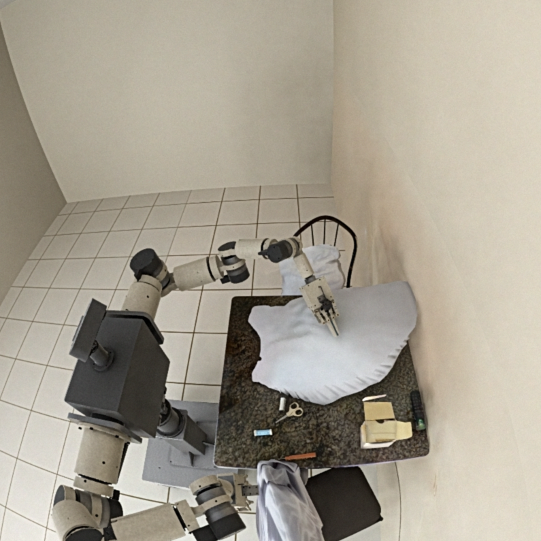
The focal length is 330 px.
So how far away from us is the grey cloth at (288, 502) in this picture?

Close to 80.6 cm.

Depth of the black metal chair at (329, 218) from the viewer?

It's roughly 158.1 cm from the lens.

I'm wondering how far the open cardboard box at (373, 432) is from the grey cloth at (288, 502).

Straight line: 34.4 cm.

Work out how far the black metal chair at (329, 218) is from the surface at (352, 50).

~125.7 cm

